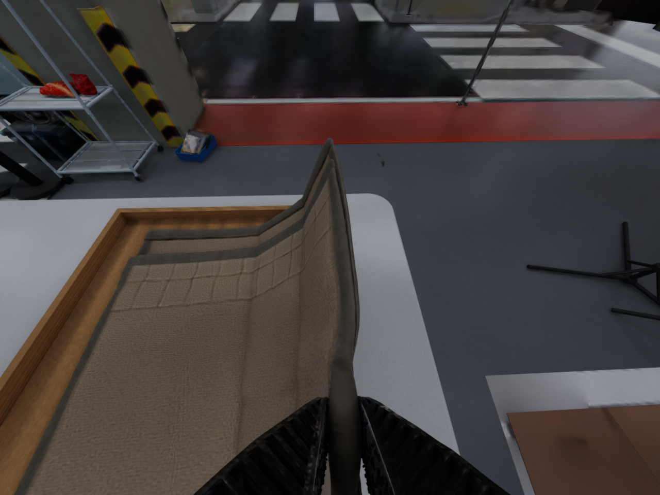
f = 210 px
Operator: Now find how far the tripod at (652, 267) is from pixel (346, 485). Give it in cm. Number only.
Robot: 185.3
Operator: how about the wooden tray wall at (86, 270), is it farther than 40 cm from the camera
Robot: No.
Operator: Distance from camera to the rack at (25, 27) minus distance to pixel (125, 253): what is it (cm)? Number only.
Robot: 67.9
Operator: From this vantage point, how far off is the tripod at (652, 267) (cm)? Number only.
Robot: 102.5
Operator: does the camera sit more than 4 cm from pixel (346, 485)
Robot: Yes.
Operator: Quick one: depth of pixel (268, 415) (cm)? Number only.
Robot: 15.8
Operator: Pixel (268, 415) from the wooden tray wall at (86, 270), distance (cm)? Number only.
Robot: 28.9
